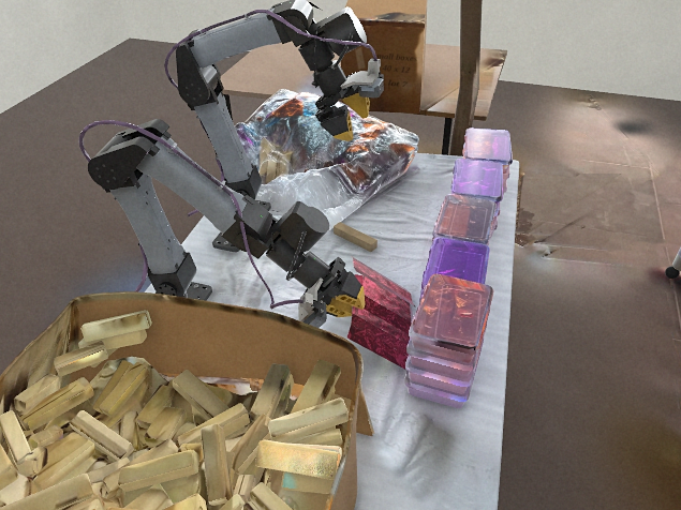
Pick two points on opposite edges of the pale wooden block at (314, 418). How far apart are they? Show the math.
Real size ≈ 11.3 cm
Opposite edges: (270, 434), (347, 408)
Apparent size = √((347 - 270)² + (434 - 408)²) = 81 px
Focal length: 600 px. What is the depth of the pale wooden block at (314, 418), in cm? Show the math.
Distance = focal length · real size / apparent size = 600 · 11.3 / 81 = 83.7 cm
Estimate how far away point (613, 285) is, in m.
2.357
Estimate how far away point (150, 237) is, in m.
1.095
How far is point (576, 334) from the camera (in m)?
2.156
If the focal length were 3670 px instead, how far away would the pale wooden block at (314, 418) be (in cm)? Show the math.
Distance = focal length · real size / apparent size = 3670 · 11.3 / 81 = 512.0 cm
